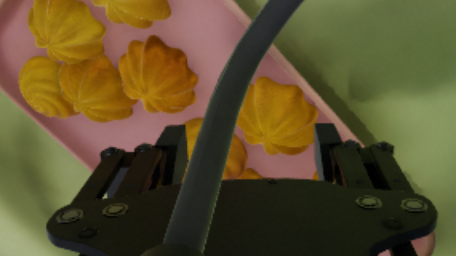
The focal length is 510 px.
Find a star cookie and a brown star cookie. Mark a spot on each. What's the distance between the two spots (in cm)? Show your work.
Star cookie: at (92, 82), depth ~ 25.7 cm
Brown star cookie: at (160, 92), depth ~ 23.9 cm
Offset in the image plane ~ 3.9 cm
Depth offset = 25.7 - 23.9 = 1.8 cm
Total distance = sqrt(offset in the image plane**2 + depth offset**2) = sqrt(3.9**2 + 1.8**2) = 4.3 cm
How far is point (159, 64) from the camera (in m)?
0.236
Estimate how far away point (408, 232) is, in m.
0.108
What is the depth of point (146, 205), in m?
0.122
